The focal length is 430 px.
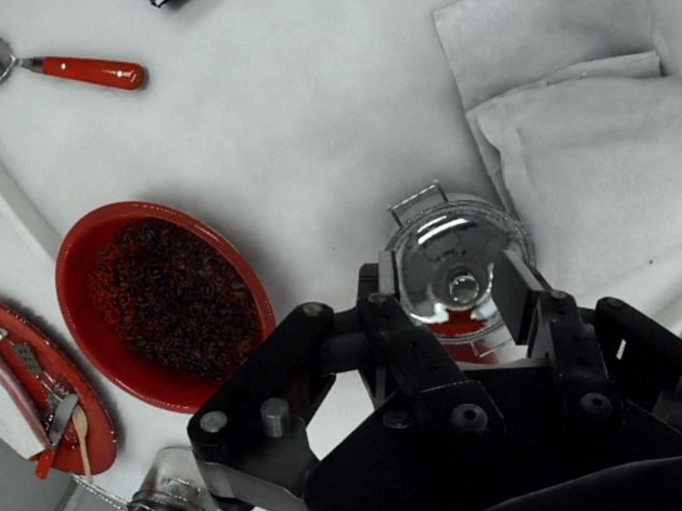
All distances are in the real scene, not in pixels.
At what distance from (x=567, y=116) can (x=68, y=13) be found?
0.34 m

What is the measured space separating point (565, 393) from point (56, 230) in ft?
1.18

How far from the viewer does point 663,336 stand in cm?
9.6

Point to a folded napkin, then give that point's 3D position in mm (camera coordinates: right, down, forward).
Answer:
(13, 419), at (-377, 192, 372)

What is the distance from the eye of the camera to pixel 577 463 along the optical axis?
0.07 meters

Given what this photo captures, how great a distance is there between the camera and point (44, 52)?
0.793ft

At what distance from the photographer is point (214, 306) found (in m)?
0.28

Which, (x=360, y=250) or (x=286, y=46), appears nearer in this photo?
(x=286, y=46)

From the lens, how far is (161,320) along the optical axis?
30.1cm

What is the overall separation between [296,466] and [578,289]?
25.6 centimetres

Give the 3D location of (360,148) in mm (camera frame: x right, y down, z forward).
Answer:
(12, -66, 262)

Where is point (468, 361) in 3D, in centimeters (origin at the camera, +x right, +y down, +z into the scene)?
(8.9, 7.5, 28.6)

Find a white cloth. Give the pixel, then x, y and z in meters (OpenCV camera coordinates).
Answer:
(587, 185), at (0.154, -0.043, 0.238)

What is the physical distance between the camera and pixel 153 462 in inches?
15.20

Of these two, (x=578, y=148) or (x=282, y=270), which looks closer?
(x=578, y=148)

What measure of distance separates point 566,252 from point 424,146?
11.6 centimetres

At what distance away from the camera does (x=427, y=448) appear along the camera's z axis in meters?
0.07

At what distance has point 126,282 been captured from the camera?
275mm

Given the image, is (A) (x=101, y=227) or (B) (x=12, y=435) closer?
(A) (x=101, y=227)
